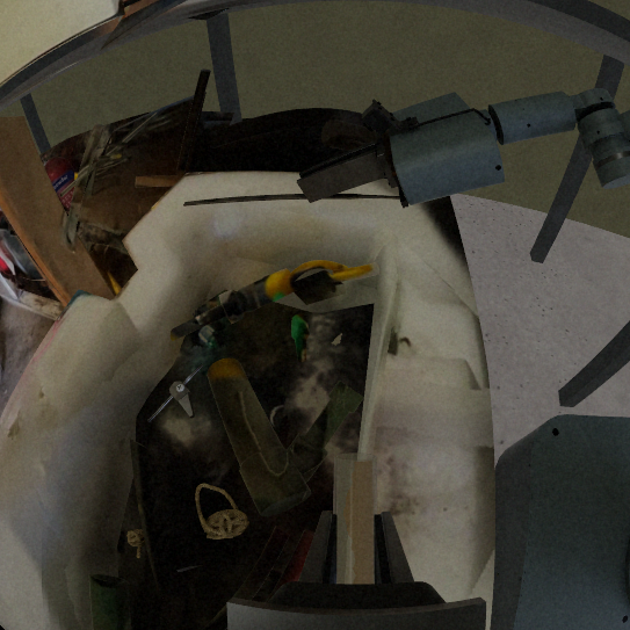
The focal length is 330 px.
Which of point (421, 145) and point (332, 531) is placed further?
point (421, 145)

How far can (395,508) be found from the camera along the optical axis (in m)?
0.171

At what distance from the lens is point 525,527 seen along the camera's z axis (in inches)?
11.85

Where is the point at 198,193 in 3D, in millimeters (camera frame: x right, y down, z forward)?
(-163, -165, 411)

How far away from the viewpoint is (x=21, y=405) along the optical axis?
0.231m

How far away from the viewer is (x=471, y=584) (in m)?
0.132

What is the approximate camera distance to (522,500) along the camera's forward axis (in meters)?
0.334

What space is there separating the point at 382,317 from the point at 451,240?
112 mm

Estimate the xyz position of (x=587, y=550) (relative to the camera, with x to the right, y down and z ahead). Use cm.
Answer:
(35.4, 32.9, 24.6)

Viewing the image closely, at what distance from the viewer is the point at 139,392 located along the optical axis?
0.964ft

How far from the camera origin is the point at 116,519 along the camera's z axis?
0.240 metres

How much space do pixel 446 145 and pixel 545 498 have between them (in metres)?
0.444

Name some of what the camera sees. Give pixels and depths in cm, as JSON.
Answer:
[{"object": "dark green cylinder", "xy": [118, 592], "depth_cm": 16.7}, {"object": "red handled pliers", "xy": [277, 534], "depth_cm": 20.4}]

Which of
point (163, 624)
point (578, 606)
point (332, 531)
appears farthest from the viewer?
point (578, 606)

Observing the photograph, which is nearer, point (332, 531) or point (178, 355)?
point (332, 531)

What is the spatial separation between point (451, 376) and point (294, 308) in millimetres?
197

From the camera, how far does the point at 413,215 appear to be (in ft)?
1.120

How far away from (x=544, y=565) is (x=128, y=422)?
20.62 inches
